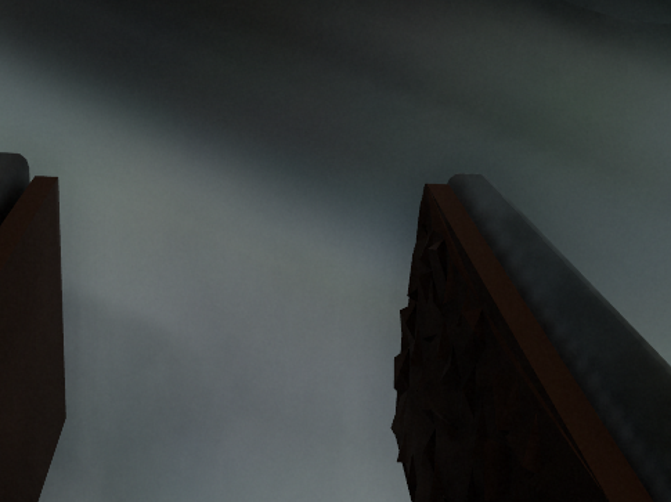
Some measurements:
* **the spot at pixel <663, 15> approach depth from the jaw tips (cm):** 3
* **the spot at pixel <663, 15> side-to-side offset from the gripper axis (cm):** right 5
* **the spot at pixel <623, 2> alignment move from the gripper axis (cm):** right 4, then up 2
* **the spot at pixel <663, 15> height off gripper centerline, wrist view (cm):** up 2
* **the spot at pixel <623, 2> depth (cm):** 11
